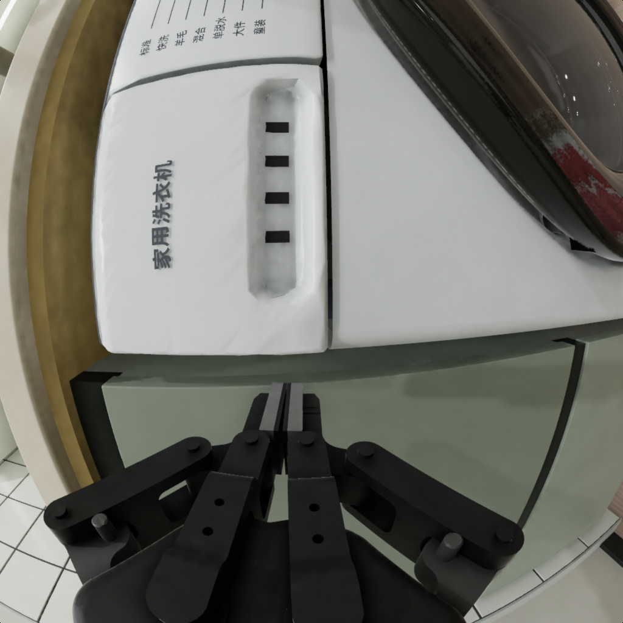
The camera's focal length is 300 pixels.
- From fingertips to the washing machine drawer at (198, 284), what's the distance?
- 7.2 cm.
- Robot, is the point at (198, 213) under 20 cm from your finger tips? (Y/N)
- Y.
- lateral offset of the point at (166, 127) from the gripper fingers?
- 6.5 cm to the left.
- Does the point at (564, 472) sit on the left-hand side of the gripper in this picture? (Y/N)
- N.
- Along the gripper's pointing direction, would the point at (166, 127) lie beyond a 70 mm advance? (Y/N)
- N.
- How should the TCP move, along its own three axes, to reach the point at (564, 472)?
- 31.6 cm to the right, 17.6 cm down and 6.4 cm forward.
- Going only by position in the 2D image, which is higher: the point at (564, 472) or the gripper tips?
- The gripper tips.
